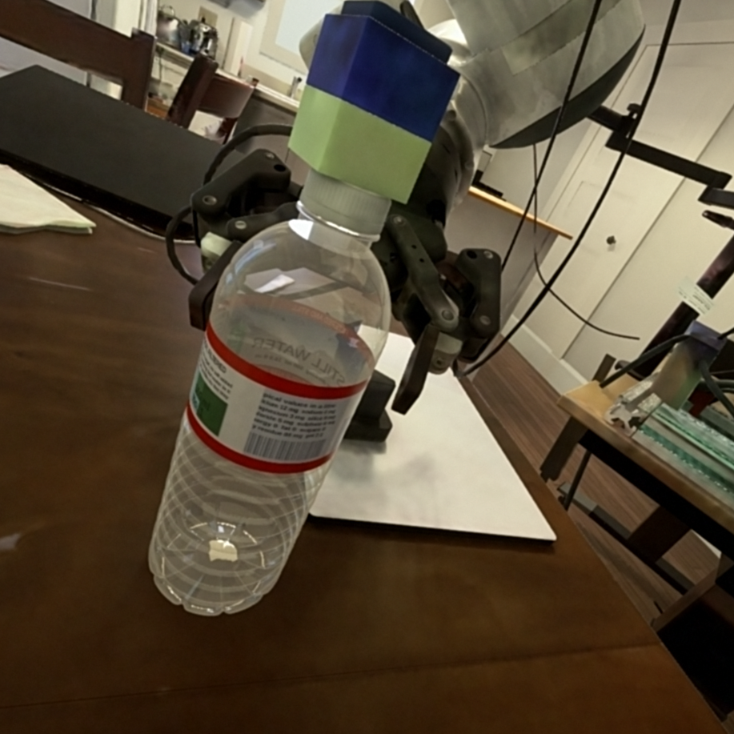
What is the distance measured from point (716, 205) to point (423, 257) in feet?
2.71

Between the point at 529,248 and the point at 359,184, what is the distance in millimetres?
1963

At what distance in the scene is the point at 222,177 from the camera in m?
0.21

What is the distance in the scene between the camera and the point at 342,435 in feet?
0.58

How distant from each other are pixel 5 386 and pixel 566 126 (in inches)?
15.57

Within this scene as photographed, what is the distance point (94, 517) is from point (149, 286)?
0.902 ft

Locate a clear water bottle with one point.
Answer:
(270, 326)

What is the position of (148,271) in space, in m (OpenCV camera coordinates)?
(-0.224, -0.098, 0.465)

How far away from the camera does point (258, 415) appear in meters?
0.15

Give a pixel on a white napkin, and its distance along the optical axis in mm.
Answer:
(22, 201), 475 mm

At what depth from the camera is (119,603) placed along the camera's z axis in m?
0.20

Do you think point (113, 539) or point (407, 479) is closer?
point (113, 539)

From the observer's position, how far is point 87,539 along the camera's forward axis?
0.22 metres

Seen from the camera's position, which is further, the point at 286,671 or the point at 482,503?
the point at 482,503

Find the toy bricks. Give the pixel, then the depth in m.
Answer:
(383, 63), 0.117 m

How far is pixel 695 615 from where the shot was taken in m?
0.53

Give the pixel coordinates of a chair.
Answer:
[10, 22]

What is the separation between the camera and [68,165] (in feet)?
1.84

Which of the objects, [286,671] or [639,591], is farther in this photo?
[639,591]

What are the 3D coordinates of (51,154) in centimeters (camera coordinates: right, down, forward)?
(-39.1, -26.4, 56.5)

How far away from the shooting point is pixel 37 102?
62.1cm
